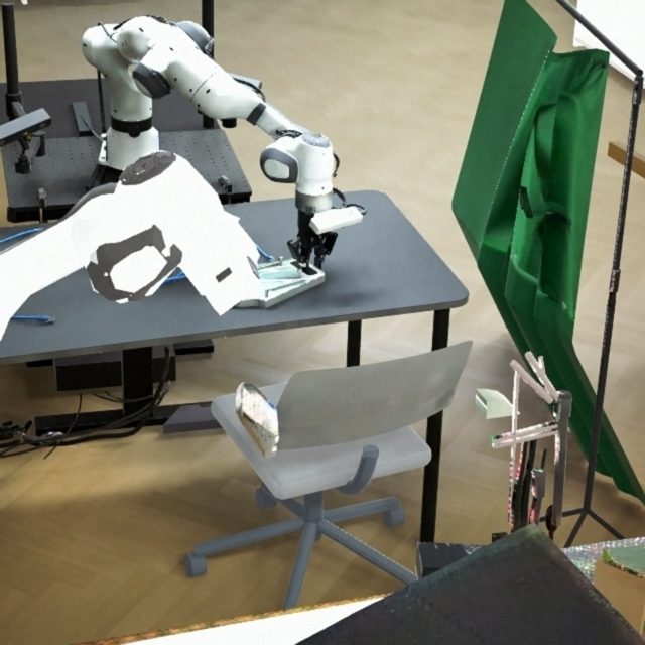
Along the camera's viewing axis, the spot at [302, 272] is 400 centimetres out.
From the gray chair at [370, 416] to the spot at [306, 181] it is 61 centimetres.
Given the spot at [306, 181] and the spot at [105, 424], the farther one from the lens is the spot at [105, 424].
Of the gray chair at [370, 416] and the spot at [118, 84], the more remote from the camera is the spot at [118, 84].
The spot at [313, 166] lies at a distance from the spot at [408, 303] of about 40 centimetres.
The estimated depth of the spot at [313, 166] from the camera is 387 centimetres.
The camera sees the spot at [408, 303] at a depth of 392 centimetres.
